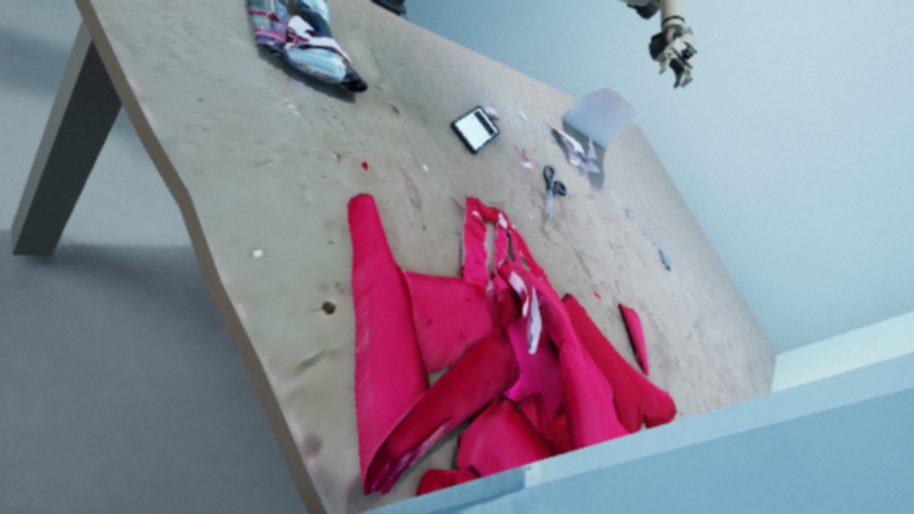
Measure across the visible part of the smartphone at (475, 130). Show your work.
Actual size: about 8.0 cm
Edges: (463, 114), (486, 144)
Apparent size = sqrt((486 - 463)^2 + (144 - 114)^2) = 38 px
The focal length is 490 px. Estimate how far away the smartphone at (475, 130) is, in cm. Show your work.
Depth = focal length * actual size / apparent size = 490 * 8.0 / 38 = 103.2 cm
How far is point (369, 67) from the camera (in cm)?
88.1
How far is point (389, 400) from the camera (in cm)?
54.9
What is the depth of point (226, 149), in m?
0.573
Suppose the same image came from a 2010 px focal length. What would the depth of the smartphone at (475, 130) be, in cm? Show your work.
Depth = focal length * actual size / apparent size = 2010 * 8.0 / 38 = 423.2 cm
